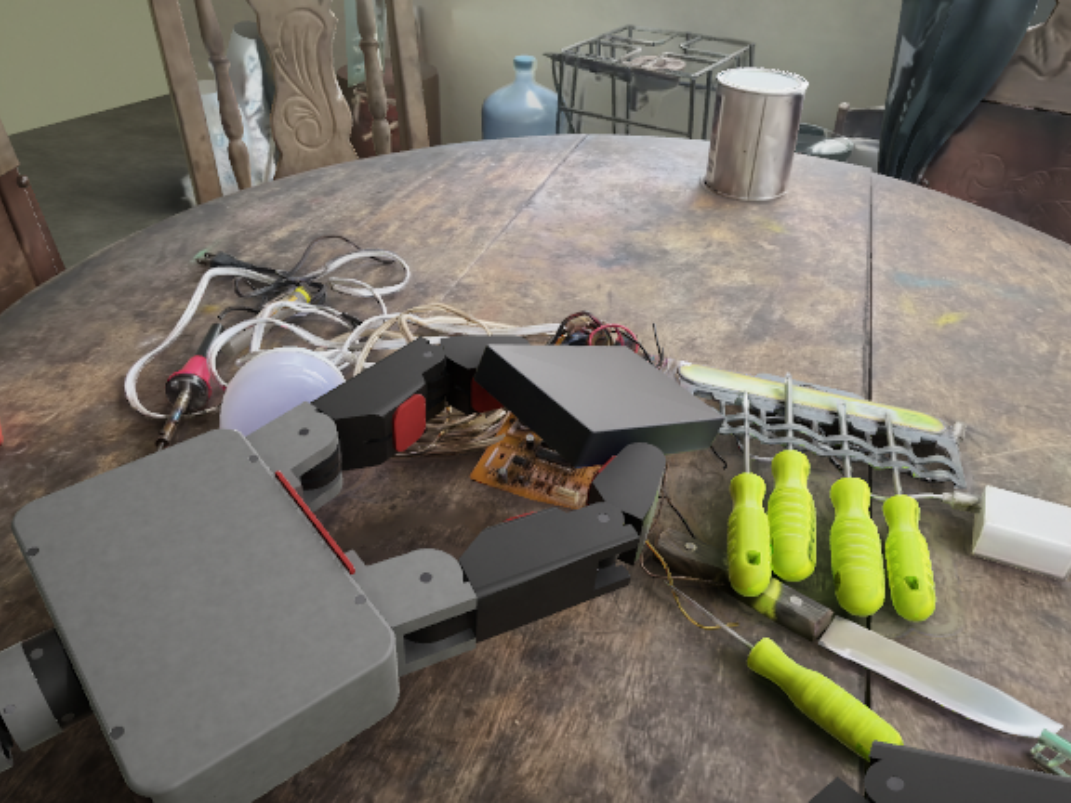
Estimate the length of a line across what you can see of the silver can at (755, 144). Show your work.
True span ≈ 12.4 cm
Edge pixels: (749, 200), (761, 91)
Span in pixels = sqrt((761 - 749)^2 + (200 - 91)^2) = 110 px
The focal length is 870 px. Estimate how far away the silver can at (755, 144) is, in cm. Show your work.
Distance = focal length * true span / span in pixels = 870 * 12.4 / 110 = 98.1 cm
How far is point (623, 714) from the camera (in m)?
0.45
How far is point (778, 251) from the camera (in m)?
0.91
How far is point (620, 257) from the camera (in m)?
0.89
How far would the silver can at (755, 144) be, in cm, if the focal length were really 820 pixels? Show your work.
Distance = focal length * true span / span in pixels = 820 * 12.4 / 110 = 92.4 cm
